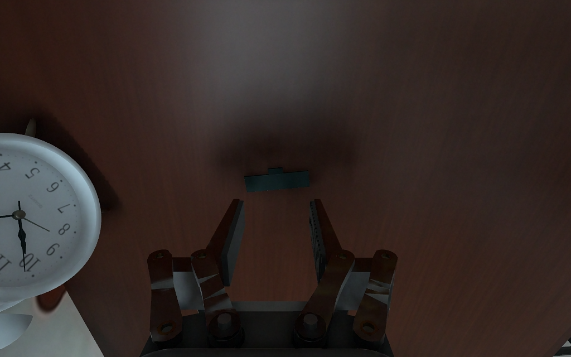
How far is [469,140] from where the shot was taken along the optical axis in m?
0.230

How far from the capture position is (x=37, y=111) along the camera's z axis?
21.7cm

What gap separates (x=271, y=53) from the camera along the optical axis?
0.197 metres

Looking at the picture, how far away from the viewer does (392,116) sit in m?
0.220

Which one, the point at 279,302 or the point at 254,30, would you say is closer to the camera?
the point at 279,302

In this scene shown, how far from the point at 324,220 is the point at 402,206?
0.119 m

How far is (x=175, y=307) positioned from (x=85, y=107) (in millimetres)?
181

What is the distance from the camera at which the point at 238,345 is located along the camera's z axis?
10.3 centimetres

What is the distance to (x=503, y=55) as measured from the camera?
0.198 m

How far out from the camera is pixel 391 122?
0.729ft

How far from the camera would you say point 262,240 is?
0.284 metres

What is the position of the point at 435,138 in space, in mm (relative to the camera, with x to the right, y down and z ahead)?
(116, -31, 229)

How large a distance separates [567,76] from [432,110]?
9.1cm

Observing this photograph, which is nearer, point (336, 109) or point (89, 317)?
point (336, 109)

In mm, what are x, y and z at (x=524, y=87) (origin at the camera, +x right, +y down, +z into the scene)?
(169, -64, 209)

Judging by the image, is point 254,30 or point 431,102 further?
point 431,102

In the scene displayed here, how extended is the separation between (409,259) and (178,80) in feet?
0.873
